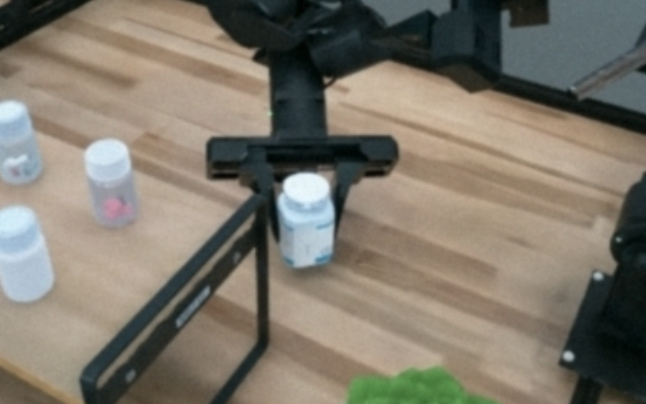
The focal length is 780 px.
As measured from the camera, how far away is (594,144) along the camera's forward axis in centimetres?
95.0

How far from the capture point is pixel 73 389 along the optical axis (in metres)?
0.48

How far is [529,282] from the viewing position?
0.77m

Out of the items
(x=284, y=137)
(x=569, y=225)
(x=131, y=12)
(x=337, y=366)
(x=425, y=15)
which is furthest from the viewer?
(x=131, y=12)

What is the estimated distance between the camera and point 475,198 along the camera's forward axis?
86.3 centimetres

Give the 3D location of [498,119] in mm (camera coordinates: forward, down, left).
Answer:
(984, -105, -223)

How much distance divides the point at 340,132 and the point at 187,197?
363mm

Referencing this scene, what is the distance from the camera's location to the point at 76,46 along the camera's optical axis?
1090 mm

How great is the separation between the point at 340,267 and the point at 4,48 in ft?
2.05

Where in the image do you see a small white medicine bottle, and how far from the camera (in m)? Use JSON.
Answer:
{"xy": [33, 267], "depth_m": 0.515}

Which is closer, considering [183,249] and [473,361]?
[183,249]

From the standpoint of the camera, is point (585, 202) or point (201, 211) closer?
point (201, 211)

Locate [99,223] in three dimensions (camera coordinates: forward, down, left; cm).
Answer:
(59.5, 1.6, 17.2)

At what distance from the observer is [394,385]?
48.5cm

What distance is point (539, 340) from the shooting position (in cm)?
71.4

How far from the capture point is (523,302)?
2.456 feet

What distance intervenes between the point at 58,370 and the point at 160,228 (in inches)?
5.50

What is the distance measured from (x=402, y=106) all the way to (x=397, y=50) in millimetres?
112
